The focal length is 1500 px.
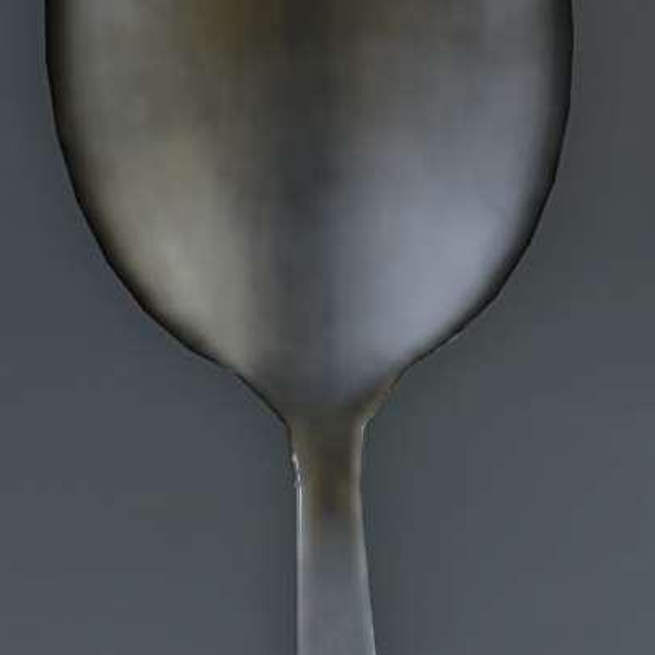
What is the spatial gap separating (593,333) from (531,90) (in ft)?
0.08

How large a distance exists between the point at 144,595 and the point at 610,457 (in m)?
0.05

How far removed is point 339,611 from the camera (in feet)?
0.43

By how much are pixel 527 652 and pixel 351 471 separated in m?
0.03

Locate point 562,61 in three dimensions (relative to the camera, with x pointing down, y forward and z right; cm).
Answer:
(-2.1, 11.8, 1.8)

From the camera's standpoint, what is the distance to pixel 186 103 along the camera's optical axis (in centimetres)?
12.2

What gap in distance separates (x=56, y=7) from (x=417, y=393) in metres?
0.05

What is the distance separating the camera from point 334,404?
12.7cm

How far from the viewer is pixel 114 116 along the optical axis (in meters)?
0.12

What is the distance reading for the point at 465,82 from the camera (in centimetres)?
12.1

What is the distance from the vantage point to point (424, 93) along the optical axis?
0.403 ft

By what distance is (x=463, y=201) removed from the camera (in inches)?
4.89

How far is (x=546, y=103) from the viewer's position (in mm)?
119

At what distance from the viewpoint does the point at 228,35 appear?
12.2 centimetres

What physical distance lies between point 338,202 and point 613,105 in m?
0.02

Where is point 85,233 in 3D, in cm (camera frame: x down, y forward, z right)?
(-0.8, 12.9, -2.1)

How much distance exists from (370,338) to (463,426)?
0.049 feet

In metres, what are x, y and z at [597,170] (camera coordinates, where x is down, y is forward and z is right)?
(-0.013, 0.127, 0.023)
